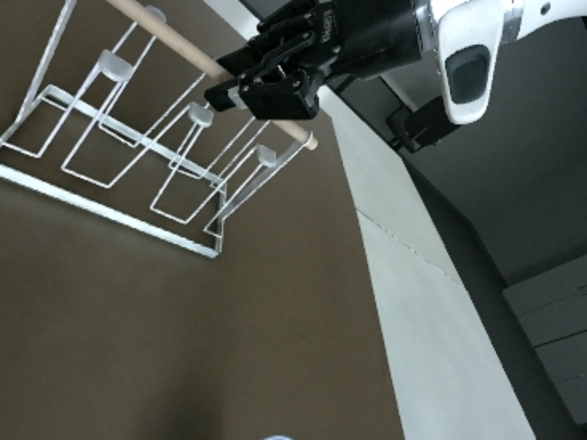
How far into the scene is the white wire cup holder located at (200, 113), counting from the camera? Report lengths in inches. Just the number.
10.2
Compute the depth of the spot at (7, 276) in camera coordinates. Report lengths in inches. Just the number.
9.9
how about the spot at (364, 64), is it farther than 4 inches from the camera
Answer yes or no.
yes
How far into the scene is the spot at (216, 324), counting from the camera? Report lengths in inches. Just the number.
14.0
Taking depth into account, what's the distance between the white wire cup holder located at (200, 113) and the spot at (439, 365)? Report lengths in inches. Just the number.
26.3
